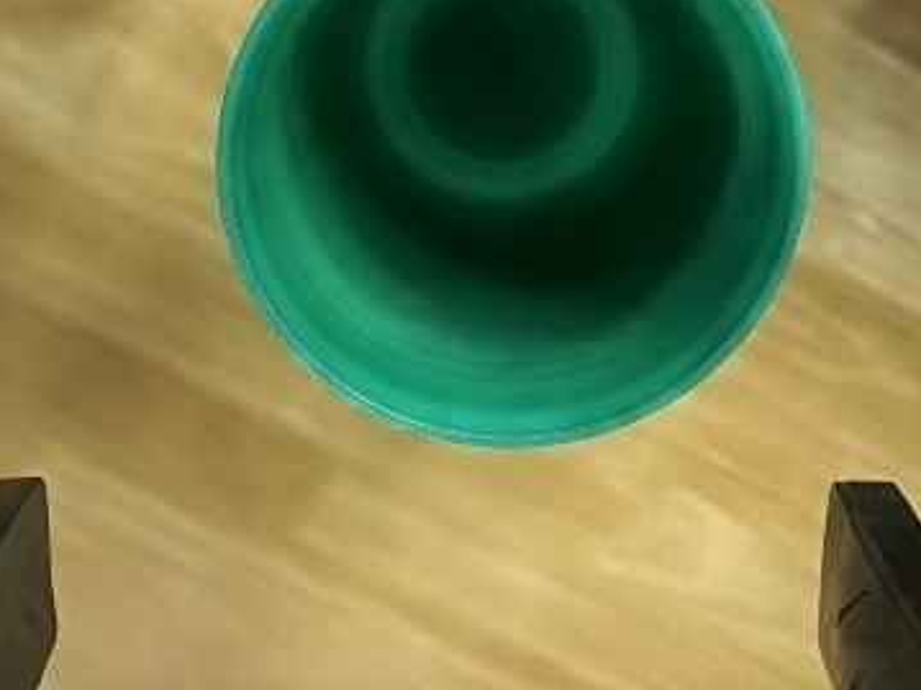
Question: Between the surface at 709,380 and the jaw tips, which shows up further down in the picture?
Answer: the jaw tips

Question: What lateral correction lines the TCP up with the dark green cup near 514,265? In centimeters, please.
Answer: right by 1.0 cm

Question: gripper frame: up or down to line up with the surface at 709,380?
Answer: down

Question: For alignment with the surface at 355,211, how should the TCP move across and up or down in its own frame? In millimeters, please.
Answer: left by 16 mm, up by 17 mm

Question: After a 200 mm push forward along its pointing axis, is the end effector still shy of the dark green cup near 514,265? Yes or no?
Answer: no

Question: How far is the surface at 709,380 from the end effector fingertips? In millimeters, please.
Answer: 116 mm

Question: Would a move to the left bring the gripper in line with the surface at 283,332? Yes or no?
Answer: yes

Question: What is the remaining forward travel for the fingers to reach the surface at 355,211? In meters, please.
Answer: 0.066 m

